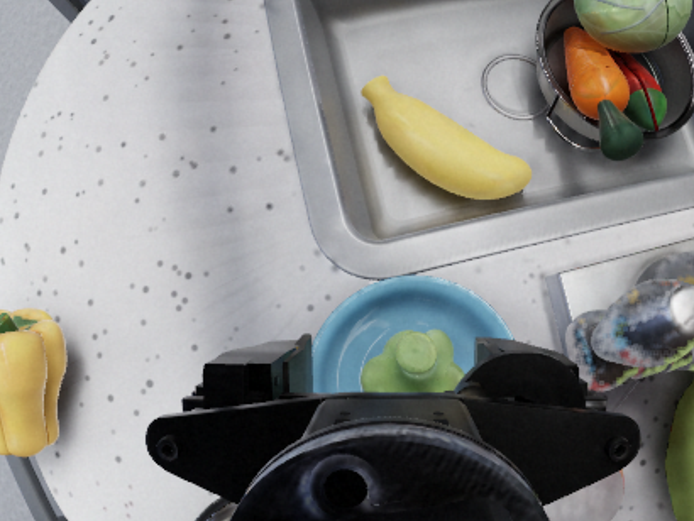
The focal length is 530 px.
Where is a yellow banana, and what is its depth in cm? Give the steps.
Position in the image: (417, 131)
Edges: (374, 108), (514, 193)
Size in the image = √((514 − 374)² + (193 − 108)²) = 164 px
True size ≈ 8.3 cm
Depth = focal length × true size ÷ size in the image = 530 × 8.3 ÷ 164 = 26.8 cm
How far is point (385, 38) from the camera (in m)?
0.284
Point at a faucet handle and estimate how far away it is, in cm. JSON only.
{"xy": [666, 312], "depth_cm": 10.8}
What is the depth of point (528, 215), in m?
0.210
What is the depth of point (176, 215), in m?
0.210
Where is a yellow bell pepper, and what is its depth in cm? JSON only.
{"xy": [22, 384], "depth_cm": 16.3}
